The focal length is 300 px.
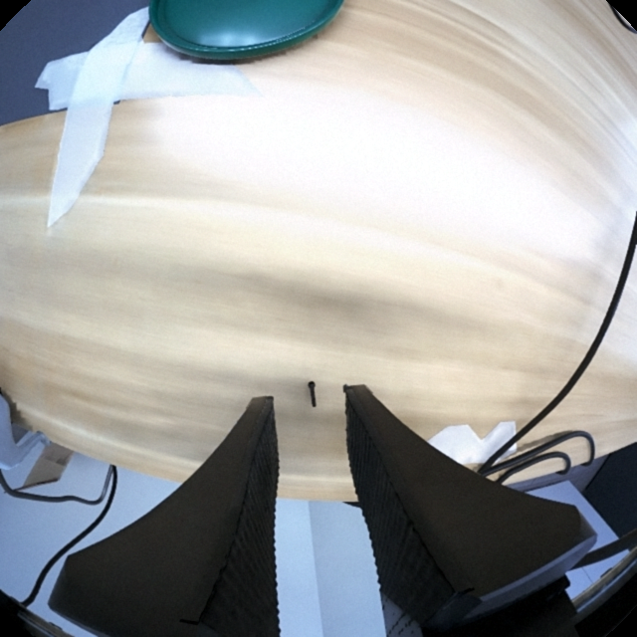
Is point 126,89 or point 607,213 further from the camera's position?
point 607,213

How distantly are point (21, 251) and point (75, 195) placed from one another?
49mm

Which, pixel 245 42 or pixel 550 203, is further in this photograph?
pixel 550 203

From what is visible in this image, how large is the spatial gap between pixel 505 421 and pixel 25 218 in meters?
0.297

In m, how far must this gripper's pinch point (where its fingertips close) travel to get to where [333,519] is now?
1.196

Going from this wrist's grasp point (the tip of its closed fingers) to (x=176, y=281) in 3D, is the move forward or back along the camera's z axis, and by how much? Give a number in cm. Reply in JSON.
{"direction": "forward", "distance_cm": 2.4}

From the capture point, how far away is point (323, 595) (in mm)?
656

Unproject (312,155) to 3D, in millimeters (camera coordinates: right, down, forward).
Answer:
(-2, -62, 101)

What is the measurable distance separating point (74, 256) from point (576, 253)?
26.5cm

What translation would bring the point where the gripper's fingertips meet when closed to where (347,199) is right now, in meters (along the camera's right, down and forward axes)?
(0.014, -0.075, 0.021)

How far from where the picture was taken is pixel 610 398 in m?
0.173

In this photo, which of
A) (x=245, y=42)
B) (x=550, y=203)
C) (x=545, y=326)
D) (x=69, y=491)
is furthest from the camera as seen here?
(x=69, y=491)

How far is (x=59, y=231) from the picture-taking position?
0.096 metres

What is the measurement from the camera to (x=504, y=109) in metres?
0.097

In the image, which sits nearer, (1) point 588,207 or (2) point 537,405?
(1) point 588,207

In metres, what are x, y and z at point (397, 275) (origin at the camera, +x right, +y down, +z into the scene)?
(0.033, -0.018, 0.119)

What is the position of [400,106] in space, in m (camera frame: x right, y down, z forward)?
(0.034, -0.087, 0.096)

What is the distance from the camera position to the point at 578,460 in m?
0.196

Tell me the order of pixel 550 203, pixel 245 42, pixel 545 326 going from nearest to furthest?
pixel 245 42 → pixel 550 203 → pixel 545 326

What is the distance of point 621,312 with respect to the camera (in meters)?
0.143

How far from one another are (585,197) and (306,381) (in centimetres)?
19.3

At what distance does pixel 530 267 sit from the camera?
4.86 inches

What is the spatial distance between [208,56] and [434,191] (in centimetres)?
10.9

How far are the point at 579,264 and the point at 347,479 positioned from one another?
190 millimetres

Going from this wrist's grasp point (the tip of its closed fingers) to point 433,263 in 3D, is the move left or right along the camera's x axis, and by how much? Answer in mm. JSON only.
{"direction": "right", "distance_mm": 52}

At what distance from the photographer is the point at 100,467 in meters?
0.859

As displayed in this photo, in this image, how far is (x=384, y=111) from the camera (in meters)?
0.097
